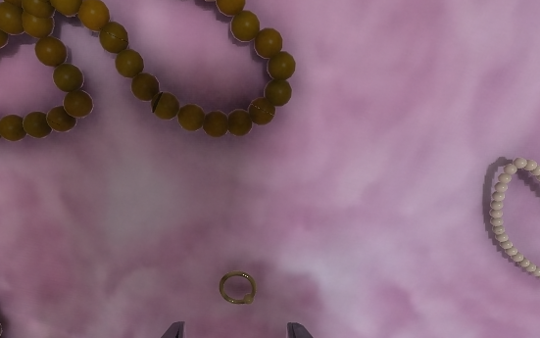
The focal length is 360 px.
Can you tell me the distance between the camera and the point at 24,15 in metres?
0.08

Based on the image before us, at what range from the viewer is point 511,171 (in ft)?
0.36

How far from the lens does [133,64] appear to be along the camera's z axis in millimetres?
91

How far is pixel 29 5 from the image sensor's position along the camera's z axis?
0.263ft

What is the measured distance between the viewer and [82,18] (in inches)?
3.33

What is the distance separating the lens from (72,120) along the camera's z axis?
0.310ft

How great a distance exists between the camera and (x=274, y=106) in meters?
0.10

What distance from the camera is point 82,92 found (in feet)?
0.30
